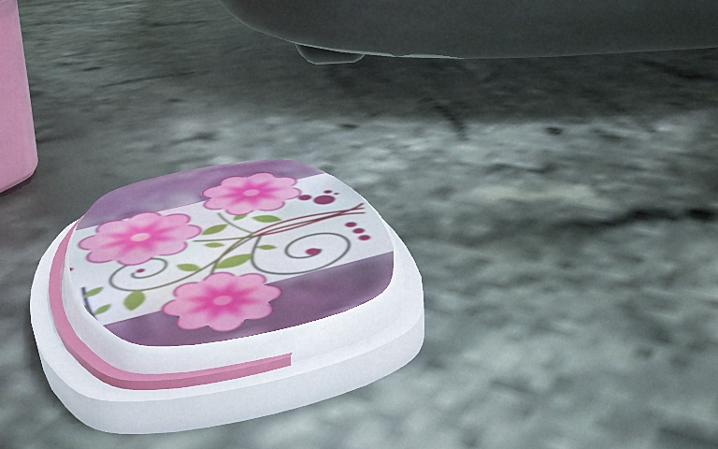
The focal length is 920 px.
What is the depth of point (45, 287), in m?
0.370
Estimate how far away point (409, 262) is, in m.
0.370
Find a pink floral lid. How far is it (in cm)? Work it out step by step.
Pixel: (202, 302)
Opposite edges: (34, 335), (409, 252)
Span in pixels = sqrt((409 - 34)^2 + (335 - 252)^2) = 384 px
Actual span: about 14.3 cm
Depth = focal length * actual span / span in pixels = 920 * 14.3 / 384 = 34.3 cm
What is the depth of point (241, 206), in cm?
40.0
